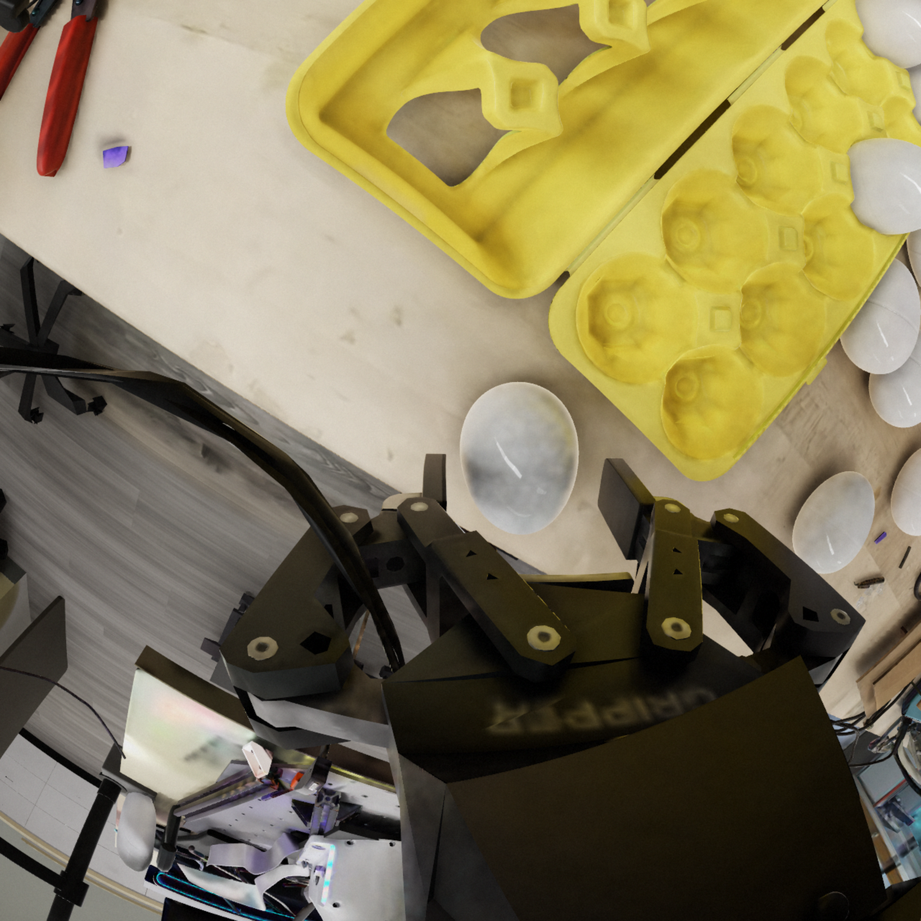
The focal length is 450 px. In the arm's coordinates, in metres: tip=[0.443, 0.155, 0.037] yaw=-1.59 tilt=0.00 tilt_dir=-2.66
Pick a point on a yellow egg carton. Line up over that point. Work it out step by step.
Yellow egg carton: at (747, 306)
Going straight down, the gripper lands at: (514, 447)
Offset right in the picture ≈ 0.102 m
Offset up in the picture ≈ 0.074 m
Picture right, in the arm's axes = (cos(yaw), sin(yaw)) = (cos(-1.59), sin(-1.59)) = (-0.019, -1.000)
Picture up, in the arm's axes = (-sin(yaw), cos(yaw)) = (1.000, -0.019)
Move = offset right × picture right + offset up × picture up = 0.102 × (-0.019, -1.000) + 0.074 × (1.000, -0.019) = (0.072, -0.103) m
Target = tip + move = (0.443, 0.155) + (0.072, -0.103) = (0.515, 0.052) m
Distance to move = √(0.072² + (-0.103)²) = 0.126 m
Lined up already (within 0.02 m)? 0.126 ≥ 0.02, so no
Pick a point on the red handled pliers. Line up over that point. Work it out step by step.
Red handled pliers: at (50, 157)
Going straight down, the gripper lands at: (514, 447)
Offset right in the picture ≈ -0.226 m
Offset up in the picture ≈ 0.152 m
Picture right, in the arm's axes = (cos(yaw), sin(yaw)) = (cos(-1.59), sin(-1.59)) = (-0.019, -1.000)
Picture up, in the arm's axes = (-sin(yaw), cos(yaw)) = (1.000, -0.019)
Move = offset right × picture right + offset up × picture up = -0.226 × (-0.019, -1.000) + 0.152 × (1.000, -0.019) = (0.156, 0.223) m
Target = tip + move = (0.443, 0.155) + (0.156, 0.223) = (0.599, 0.378) m
Distance to move = √(0.156² + 0.223²) = 0.272 m
Lined up already (within 0.02 m)? 0.272 ≥ 0.02, so no
